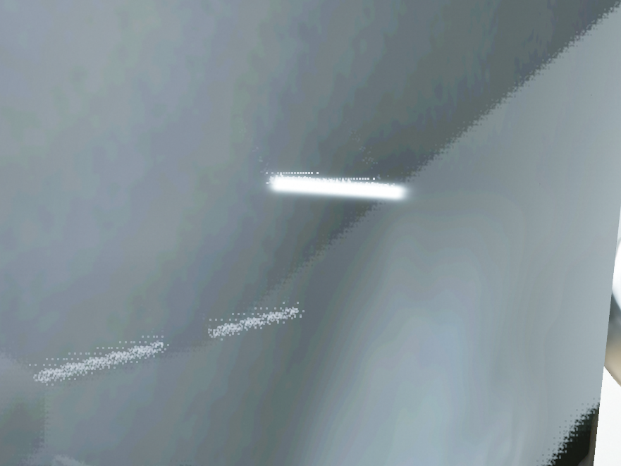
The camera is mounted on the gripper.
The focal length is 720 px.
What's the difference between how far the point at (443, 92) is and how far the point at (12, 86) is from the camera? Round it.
Close to 0.13 metres.
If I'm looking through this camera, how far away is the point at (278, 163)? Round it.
Roughly 0.19 metres.
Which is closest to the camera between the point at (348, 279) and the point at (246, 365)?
The point at (246, 365) is in front.
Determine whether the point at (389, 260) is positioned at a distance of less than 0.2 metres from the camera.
No
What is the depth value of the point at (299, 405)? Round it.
About 0.21 metres from the camera.
